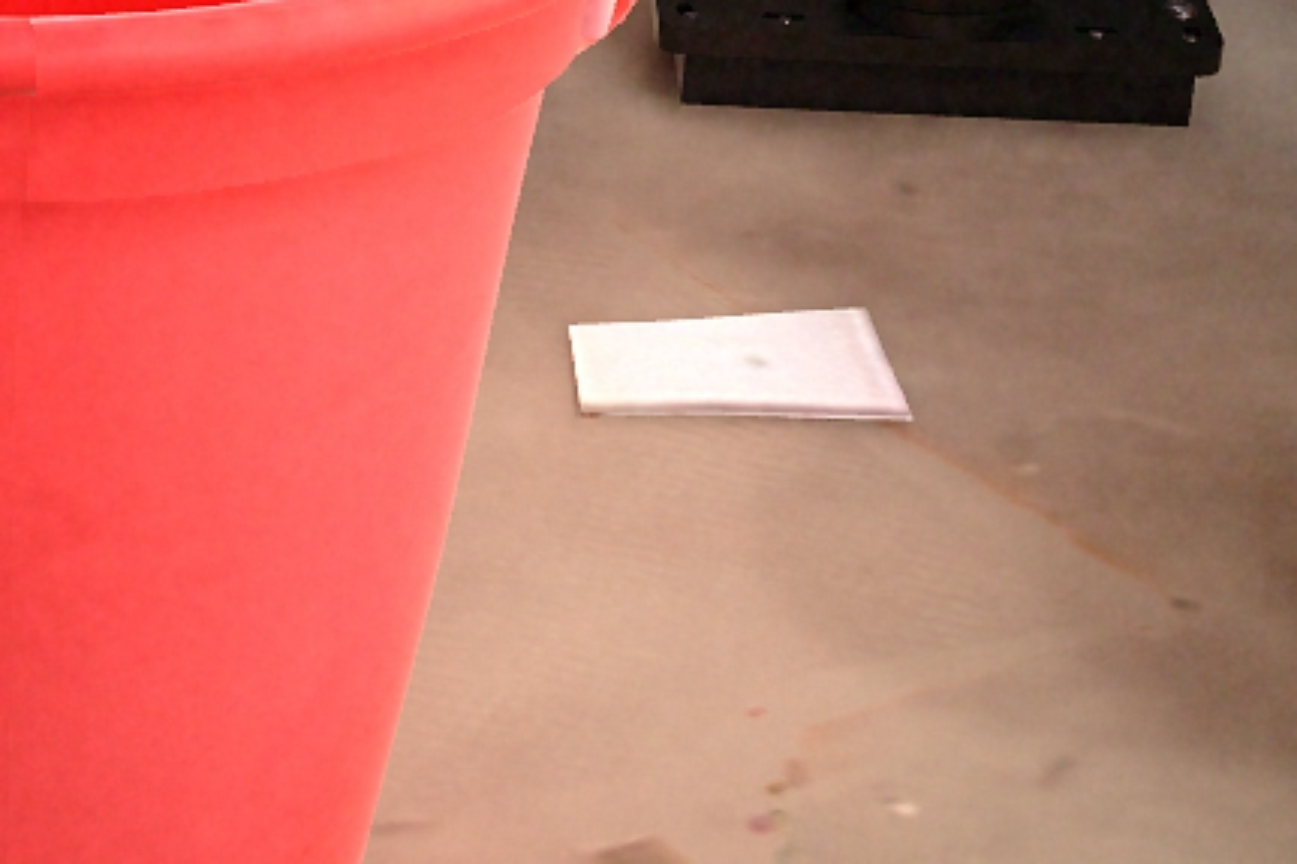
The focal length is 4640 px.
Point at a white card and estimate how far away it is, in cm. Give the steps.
Pixel: (633, 359)
Endpoints: (575, 361), (890, 364)
Size in pixels = √((890 − 575)² + (364 − 361)²) = 315 px
Physical size ≈ 9.9 cm
Distance = focal length × physical size ÷ size in pixels = 4640 × 9.9 ÷ 315 = 145.8 cm
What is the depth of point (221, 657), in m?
1.03
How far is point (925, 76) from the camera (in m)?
1.63
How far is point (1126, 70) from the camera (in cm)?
162.6
